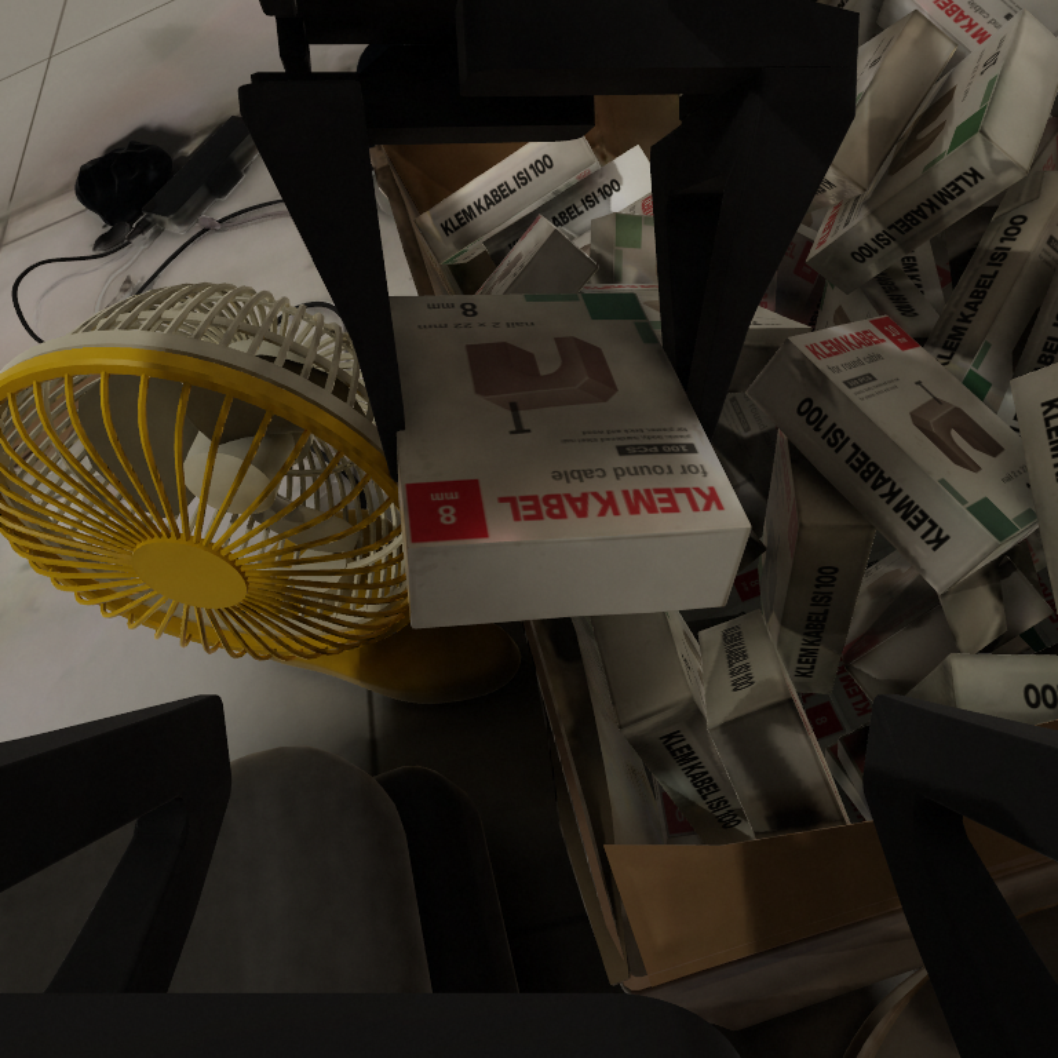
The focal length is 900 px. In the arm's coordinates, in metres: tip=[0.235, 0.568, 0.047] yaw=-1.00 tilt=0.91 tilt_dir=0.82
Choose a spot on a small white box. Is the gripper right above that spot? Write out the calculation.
Small white box: pixel (548, 499)
Where the gripper would land: (702, 906)
Error right in the picture: about -0.007 m
Error up in the picture: about 0.057 m
Picture right, in the arm's axes = (cos(yaw), sin(yaw)) = (cos(-1.00), sin(-1.00)) = (0.540, -0.841)
Picture up, in the arm's axes = (-sin(yaw), cos(yaw)) = (0.841, 0.540)
Move = error right * picture right + error up * picture up = -0.007 * (0.540, -0.841) + 0.057 * (0.841, 0.540) = (0.044, 0.037) m
Goal = tip + move = (0.235, 0.568) + (0.044, 0.037) = (0.279, 0.605) m
Distance to move = sqrt(0.044^2 + 0.037^2) = 0.057 m
Lined up (within 0.02 m)? 0.057 >= 0.02, so no
